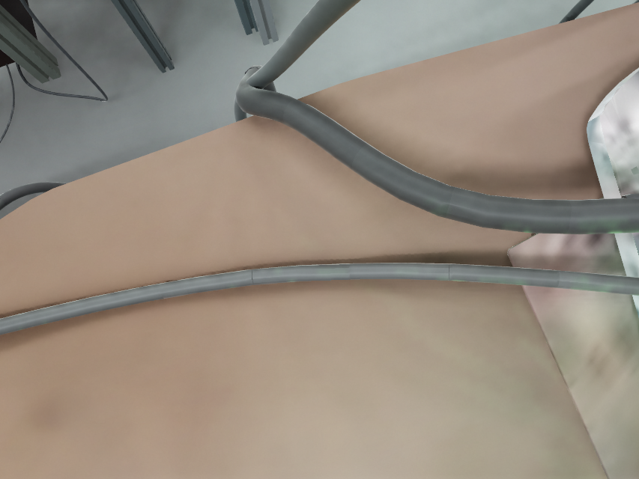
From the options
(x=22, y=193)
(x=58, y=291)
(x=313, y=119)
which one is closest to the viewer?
(x=313, y=119)

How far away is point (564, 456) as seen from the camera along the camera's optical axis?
0.565 ft

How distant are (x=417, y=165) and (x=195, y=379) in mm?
124

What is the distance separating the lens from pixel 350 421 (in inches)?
7.04

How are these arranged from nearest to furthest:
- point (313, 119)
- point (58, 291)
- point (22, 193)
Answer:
point (313, 119) → point (58, 291) → point (22, 193)

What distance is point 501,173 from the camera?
0.636ft

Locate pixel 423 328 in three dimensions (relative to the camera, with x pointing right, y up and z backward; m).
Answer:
(0.040, -0.034, -0.184)

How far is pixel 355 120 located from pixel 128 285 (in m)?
0.12

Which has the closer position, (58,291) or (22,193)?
(58,291)

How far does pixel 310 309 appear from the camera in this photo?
7.39 inches

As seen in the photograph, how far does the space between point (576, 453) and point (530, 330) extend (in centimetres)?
4.6

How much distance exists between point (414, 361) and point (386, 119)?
0.329 feet

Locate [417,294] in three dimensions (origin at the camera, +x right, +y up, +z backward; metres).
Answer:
(0.039, -0.022, -0.186)

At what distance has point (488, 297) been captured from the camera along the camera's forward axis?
0.606 ft

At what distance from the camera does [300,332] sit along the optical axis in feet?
0.61

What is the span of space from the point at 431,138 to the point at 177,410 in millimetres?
149

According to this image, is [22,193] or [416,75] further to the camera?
[22,193]

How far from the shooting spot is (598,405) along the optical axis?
172mm

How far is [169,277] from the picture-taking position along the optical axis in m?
0.19

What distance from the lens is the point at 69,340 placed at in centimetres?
19.1

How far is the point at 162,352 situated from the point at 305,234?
73 mm

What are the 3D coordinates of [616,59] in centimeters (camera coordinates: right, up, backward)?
(12.6, 7.7, -20.1)

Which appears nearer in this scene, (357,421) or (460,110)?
(357,421)
